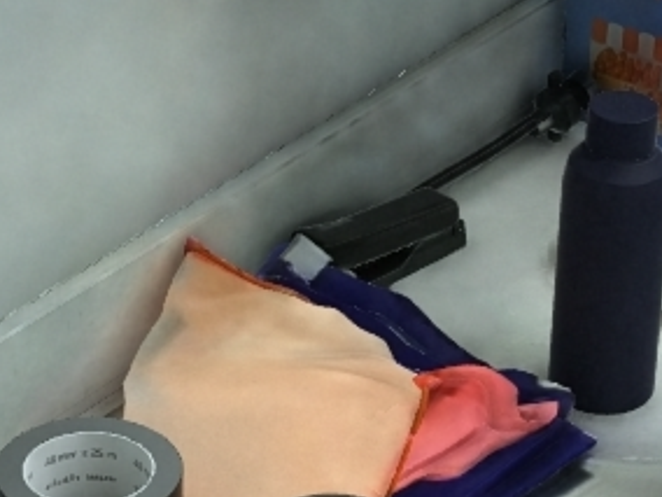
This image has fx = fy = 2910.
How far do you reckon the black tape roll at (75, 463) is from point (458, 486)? ~0.8 ft
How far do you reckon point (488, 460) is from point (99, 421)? ~0.9 ft
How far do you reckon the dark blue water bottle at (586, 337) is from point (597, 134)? ~0.5 ft
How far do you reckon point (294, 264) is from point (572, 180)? ~0.7 ft
